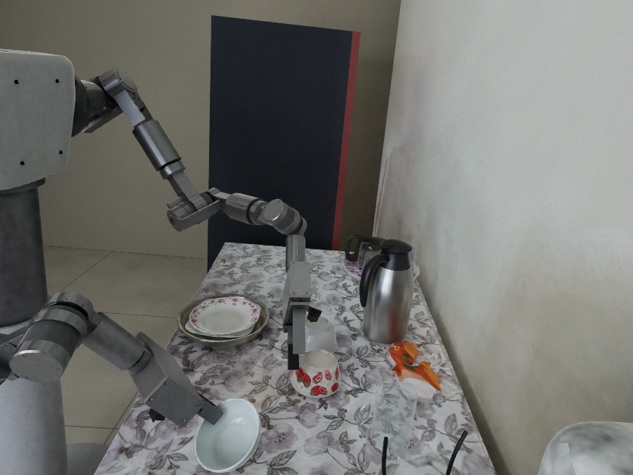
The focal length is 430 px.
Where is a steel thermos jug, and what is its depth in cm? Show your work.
Pixel: (385, 285)
Edges: (386, 254), (386, 344)
Apparent span = 344 - 254 = 90 px
Physical span ≈ 25.0 cm
Depth = focal length · physical span / apparent span = 430 · 25.0 / 90 = 119.4 cm
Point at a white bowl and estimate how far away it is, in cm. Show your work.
Pixel: (325, 370)
Edges: (316, 349), (316, 398)
Apparent span = 398 - 349 = 49 px
Physical span ≈ 10.7 cm
Depth = focal length · physical span / apparent span = 430 · 10.7 / 49 = 93.9 cm
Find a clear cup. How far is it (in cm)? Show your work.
Pixel: (399, 422)
Edges: (357, 409), (413, 419)
Apparent span = √((413 - 357)² + (419 - 409)²) = 57 px
Physical span ≈ 10.9 cm
Depth = focal length · physical span / apparent span = 430 · 10.9 / 57 = 82.2 cm
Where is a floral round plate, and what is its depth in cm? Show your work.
Pixel: (243, 313)
Edges: (189, 315), (259, 315)
Apparent span = 259 - 189 = 70 px
Physical span ≈ 18.2 cm
Depth = focal length · physical span / apparent span = 430 · 18.2 / 70 = 111.8 cm
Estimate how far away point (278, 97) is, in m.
1.729
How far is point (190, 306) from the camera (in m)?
1.196
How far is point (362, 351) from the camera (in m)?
1.133
